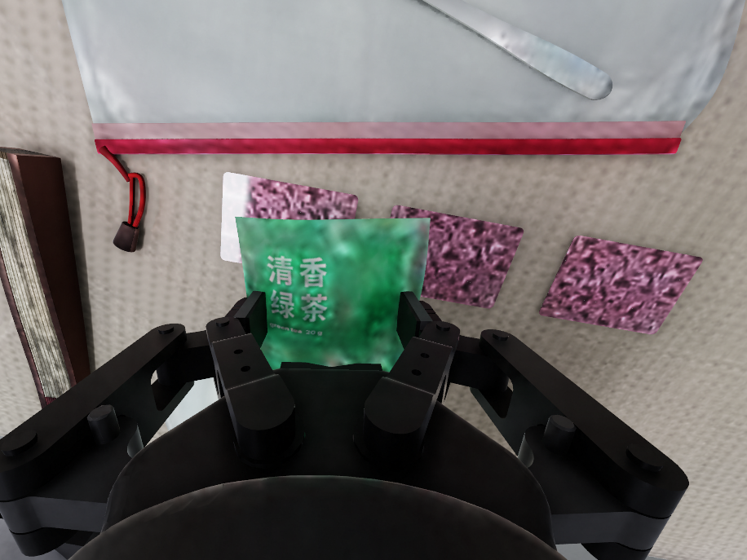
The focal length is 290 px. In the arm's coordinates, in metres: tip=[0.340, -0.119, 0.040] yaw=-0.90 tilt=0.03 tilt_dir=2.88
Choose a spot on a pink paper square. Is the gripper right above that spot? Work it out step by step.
Pink paper square: pixel (578, 293)
Going straight down, the gripper lands at: (335, 276)
Gap right in the picture ≈ 0.167 m
Gap up in the picture ≈ -0.008 m
Picture right, in the arm's axes = (cos(yaw), sin(yaw)) = (cos(-0.90), sin(-0.90)) = (0.622, -0.783)
Picture up, in the arm's axes = (-sin(yaw), cos(yaw)) = (0.783, 0.622)
Move = gap right * picture right + gap up * picture up = 0.167 * (0.622, -0.783) + (-0.008) * (0.783, 0.622) = (0.098, -0.136) m
New position = tip + move = (0.340, -0.119) + (0.098, -0.136) = (0.438, -0.255) m
Length of the move = sqrt(0.098^2 + (-0.136)^2) = 0.168 m
Lined up (within 0.02 m)? 0.168 >= 0.02, so no
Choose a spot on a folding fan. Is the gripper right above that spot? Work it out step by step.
Folding fan: pixel (30, 235)
Going straight down, the gripper lands at: (335, 276)
Gap right in the picture ≈ -0.188 m
Gap up in the picture ≈ 0.028 m
Picture right, in the arm's axes = (cos(yaw), sin(yaw)) = (cos(-0.90), sin(-0.90)) = (0.622, -0.783)
Picture up, in the arm's axes = (-sin(yaw), cos(yaw)) = (0.783, 0.622)
Move = gap right * picture right + gap up * picture up = -0.188 * (0.622, -0.783) + 0.028 * (0.783, 0.622) = (-0.095, 0.165) m
New position = tip + move = (0.340, -0.119) + (-0.095, 0.165) = (0.245, 0.046) m
Length of the move = sqrt((-0.095)^2 + 0.165^2) = 0.190 m
Lined up (within 0.02 m)? 0.190 >= 0.02, so no
